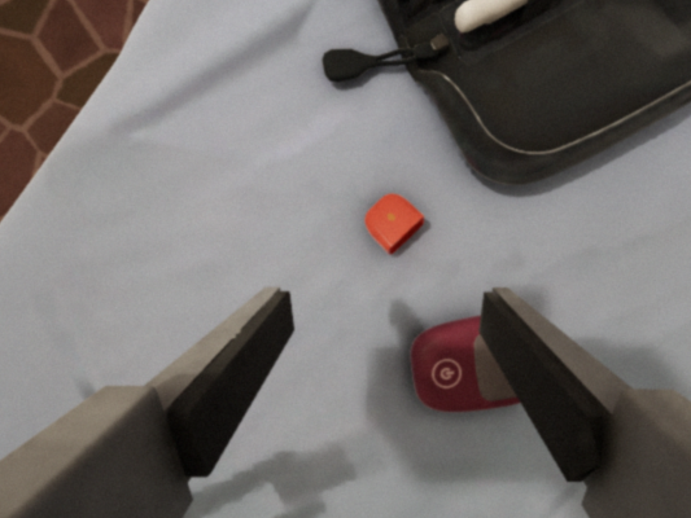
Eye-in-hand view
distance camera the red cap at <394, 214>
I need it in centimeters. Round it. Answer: 16
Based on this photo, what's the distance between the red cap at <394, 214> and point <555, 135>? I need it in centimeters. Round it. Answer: 10
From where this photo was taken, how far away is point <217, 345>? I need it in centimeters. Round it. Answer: 6
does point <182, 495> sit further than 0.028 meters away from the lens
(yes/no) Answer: Yes
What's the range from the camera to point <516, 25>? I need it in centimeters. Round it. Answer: 18
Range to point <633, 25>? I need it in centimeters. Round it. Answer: 17
